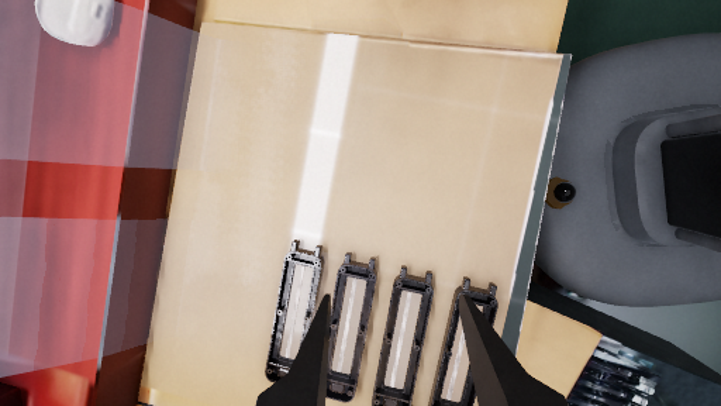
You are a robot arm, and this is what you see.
What's the camera's distance to the spot at (644, 141)?

Around 61.0 centimeters

What's the additional depth of the spot at (617, 389) compared with the spot at (418, 198)?

Around 38.0 centimeters

Give me the range from the camera to the spot at (382, 131).

Around 27.1 centimeters

Find how much deeper the spot at (701, 48) is than the spot at (197, 214) in this image.

Around 36.1 centimeters

Looking at this photo, what's the depth of the spot at (162, 355)?

Around 31.5 centimeters

How far is the spot at (644, 141) located from the spot at (382, 131)?

Around 59.5 centimeters

